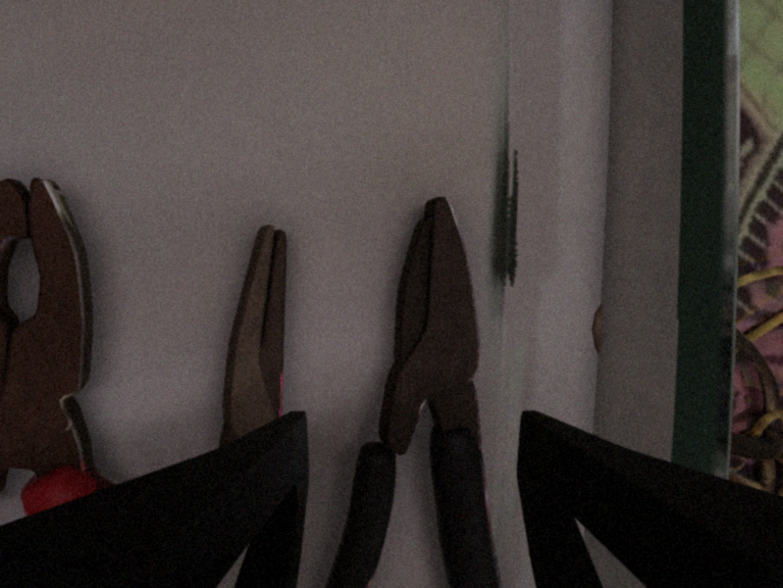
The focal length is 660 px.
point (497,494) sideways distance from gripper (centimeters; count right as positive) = +3.1
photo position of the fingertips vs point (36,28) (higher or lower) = lower
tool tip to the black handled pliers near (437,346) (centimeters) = 7.0
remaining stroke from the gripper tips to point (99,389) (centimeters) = 5.7
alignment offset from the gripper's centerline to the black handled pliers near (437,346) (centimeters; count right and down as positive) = [+0.9, +1.2]
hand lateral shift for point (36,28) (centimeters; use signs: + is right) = -9.9
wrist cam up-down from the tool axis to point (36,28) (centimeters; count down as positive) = -7.3
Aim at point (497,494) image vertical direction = down
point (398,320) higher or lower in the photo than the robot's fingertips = higher
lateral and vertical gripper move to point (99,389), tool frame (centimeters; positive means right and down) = [-8.5, +2.0]
